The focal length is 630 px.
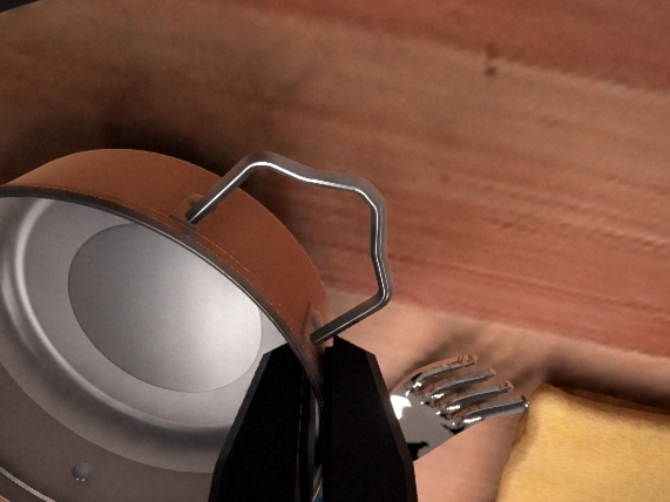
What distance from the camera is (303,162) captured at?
0.476 ft

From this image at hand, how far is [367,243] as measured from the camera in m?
0.15

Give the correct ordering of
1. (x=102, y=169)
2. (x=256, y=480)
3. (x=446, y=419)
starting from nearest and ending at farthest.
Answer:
(x=256, y=480)
(x=102, y=169)
(x=446, y=419)

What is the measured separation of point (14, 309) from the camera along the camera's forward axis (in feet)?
0.55

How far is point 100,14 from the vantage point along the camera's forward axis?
0.13 meters

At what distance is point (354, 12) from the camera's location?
12.5 cm

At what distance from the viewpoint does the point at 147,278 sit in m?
0.16

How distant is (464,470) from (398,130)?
0.11 metres

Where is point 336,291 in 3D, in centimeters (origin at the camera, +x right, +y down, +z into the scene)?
(0.0, 1.0, 16.4)

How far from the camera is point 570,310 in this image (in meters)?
0.16

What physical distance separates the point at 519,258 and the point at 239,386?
0.08 meters

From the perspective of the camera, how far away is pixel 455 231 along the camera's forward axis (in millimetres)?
150

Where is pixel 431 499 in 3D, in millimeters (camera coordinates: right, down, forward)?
(31, 81, 206)

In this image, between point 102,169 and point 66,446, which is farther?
point 66,446

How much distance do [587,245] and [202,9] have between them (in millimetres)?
100

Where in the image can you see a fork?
[426,416]

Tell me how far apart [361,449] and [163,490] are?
0.09m

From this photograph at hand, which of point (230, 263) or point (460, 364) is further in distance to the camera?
point (460, 364)
